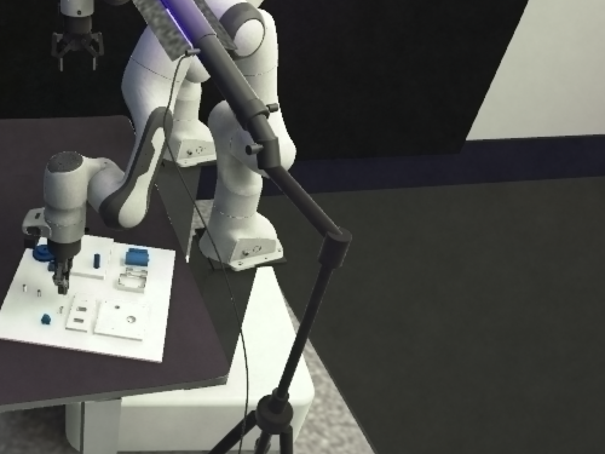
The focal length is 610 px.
How far away from the viewer does the spot at (237,133) sit in metres? Reply in plain English.
1.42 metres.
Roughly how far is the light stand at (194,19) from the spot at (237,133) in the actual scene in metres? Reply in plain English.
roughly 0.42 metres
Find the difference in distance from the camera, the spot at (110,315) versus the spot at (127,217). Report lengths in metres. Reply in plain English.
Looks like 0.18 metres.
What's the 3D distance the spot at (15,174) to the spot at (98,298) in metres? Reply in plain English.
My estimate is 0.59 metres.
